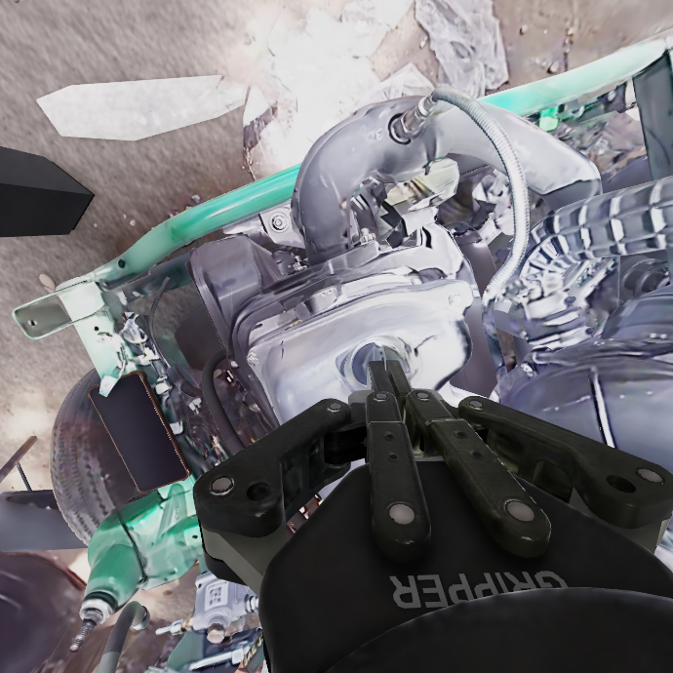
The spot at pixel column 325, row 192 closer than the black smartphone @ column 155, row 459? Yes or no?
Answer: Yes
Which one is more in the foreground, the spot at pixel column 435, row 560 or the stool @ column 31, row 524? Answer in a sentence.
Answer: The spot at pixel column 435, row 560 is in front.
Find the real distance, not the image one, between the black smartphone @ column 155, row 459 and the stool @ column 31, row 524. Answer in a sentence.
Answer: It's about 0.706m.
